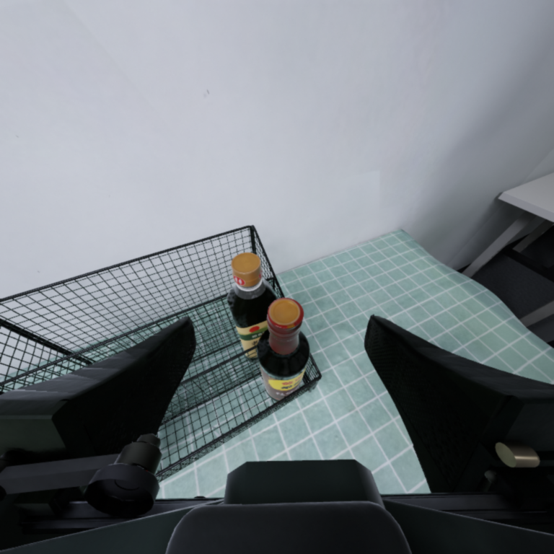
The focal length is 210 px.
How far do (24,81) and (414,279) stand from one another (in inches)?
29.53

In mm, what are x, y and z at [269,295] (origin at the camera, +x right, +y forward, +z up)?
(-9, 254, -23)

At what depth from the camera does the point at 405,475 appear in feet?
1.037

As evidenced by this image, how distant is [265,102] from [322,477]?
38.2 centimetres

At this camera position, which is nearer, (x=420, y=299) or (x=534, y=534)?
(x=534, y=534)

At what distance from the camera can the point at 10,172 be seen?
0.755ft

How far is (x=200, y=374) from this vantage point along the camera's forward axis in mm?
269

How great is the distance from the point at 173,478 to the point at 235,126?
1.762ft

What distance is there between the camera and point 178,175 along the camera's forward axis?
306mm

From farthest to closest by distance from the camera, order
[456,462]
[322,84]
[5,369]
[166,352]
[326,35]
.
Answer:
[5,369] → [322,84] → [326,35] → [166,352] → [456,462]

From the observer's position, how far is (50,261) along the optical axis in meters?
0.309

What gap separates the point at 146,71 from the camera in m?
0.224

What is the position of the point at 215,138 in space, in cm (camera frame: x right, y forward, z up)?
(-8.9, 29.5, 19.9)

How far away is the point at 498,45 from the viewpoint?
0.394 m

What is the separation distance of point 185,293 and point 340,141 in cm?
45.4

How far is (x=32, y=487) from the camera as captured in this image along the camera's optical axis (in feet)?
0.142

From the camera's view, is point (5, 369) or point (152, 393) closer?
point (152, 393)
